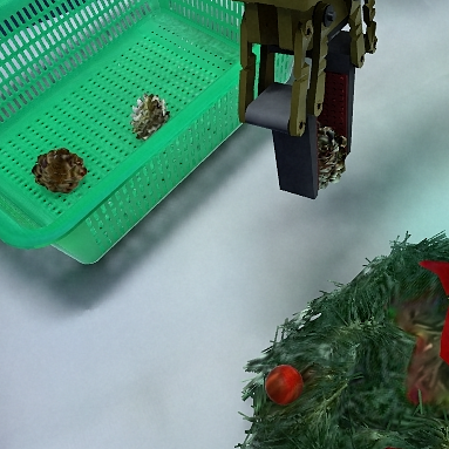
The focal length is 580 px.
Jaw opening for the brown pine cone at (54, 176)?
42 millimeters.
